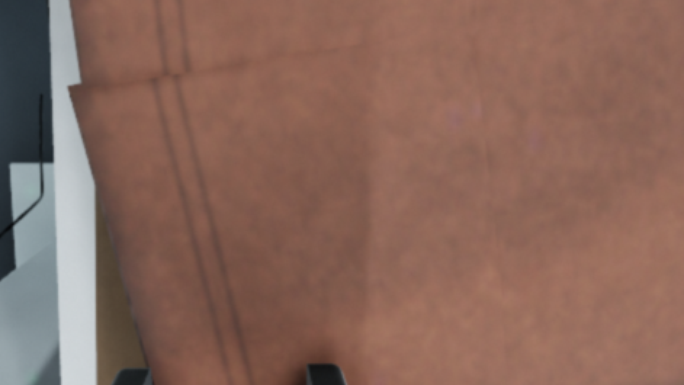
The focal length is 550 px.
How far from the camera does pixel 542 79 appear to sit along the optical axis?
4.02 inches

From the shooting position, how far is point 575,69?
103mm

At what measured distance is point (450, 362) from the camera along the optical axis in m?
0.110

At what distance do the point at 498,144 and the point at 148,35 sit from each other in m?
0.064

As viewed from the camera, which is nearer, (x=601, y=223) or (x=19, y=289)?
(x=601, y=223)

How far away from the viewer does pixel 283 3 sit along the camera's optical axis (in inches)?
3.61

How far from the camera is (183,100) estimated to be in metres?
0.091

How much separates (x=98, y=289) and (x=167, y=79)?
139 millimetres

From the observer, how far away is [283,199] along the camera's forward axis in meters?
0.098

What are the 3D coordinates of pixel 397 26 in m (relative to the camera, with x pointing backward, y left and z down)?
(-0.096, -0.009, -0.028)

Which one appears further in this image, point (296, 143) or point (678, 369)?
point (678, 369)

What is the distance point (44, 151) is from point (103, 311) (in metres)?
0.776

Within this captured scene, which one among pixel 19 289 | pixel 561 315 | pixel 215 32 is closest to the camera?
pixel 215 32

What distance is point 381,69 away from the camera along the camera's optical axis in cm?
9.6

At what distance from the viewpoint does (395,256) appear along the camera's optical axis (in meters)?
0.104

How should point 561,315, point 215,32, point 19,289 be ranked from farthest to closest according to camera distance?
point 19,289
point 561,315
point 215,32

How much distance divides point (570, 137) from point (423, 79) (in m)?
0.028

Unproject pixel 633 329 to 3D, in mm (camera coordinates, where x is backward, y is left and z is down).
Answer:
(-115, -54, 25)

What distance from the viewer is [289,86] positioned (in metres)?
0.094

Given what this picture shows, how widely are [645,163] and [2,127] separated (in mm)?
956

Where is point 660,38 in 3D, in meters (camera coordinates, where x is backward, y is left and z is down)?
(-0.104, -0.054, -0.027)

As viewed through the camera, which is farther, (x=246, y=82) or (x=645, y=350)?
(x=645, y=350)

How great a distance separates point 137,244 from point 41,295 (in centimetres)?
64.2
